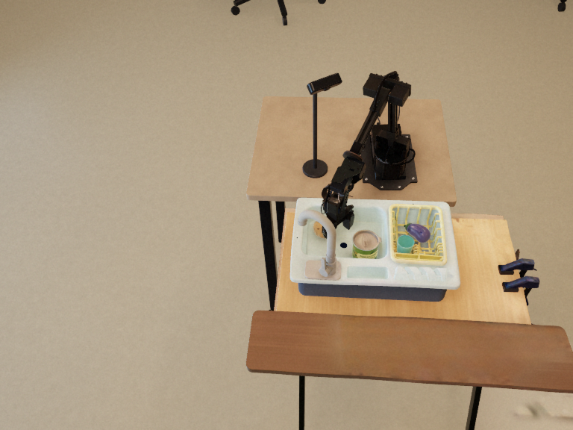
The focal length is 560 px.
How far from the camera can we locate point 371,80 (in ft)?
4.377

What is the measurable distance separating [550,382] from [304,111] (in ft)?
3.665

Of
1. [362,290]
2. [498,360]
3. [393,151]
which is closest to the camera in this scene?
[498,360]

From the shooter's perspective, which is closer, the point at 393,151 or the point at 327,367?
the point at 327,367

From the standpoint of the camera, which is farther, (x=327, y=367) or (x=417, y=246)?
(x=417, y=246)

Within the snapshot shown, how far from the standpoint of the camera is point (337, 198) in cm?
129.9

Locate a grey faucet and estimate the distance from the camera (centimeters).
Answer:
(330, 258), 124.6 centimeters

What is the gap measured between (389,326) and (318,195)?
0.527 metres

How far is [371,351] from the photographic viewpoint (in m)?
1.152

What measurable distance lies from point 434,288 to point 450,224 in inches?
7.53

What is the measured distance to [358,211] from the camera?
1.448m

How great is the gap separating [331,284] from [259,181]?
48.0 centimetres

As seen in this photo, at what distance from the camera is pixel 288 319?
3.972 ft

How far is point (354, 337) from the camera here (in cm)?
117.5

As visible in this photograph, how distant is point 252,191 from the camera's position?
5.339 ft

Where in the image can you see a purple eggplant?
(416,233)

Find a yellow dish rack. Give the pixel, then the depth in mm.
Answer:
[435, 261], 1303 mm

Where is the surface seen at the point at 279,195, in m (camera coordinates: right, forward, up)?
(-0.020, 1.611, 0.055)

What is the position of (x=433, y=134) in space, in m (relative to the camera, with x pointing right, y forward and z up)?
(0.461, 1.761, 0.252)

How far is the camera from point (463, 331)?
3.852 feet
